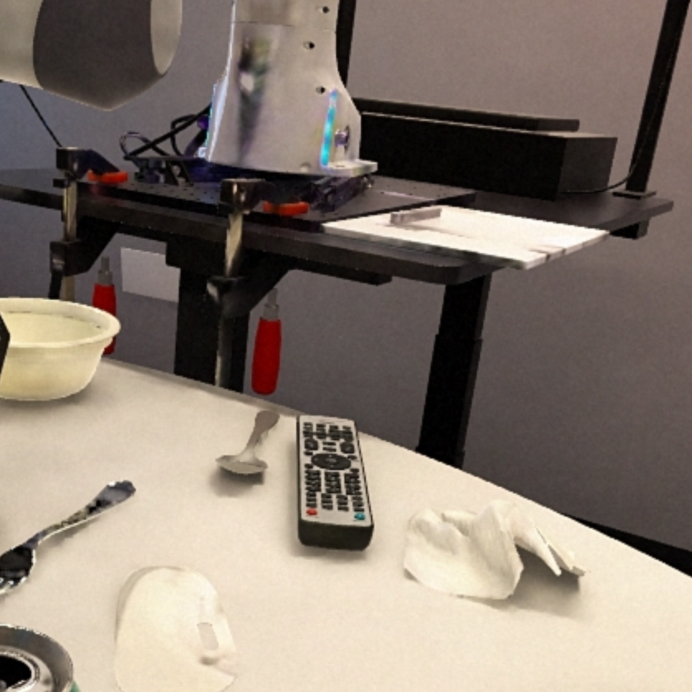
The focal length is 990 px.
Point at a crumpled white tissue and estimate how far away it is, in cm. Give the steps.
Location: (482, 552)
Endpoints: (405, 549), (566, 549)
Apparent span = 566 - 405 = 161 px
True span ≈ 10.0 cm
Depth = focal length * true span / apparent span = 990 * 10.0 / 161 = 61.5 cm
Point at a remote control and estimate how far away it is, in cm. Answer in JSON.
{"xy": [325, 512], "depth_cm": 64.6}
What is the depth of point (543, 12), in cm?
209.5
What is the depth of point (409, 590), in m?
0.605
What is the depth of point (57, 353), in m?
0.812
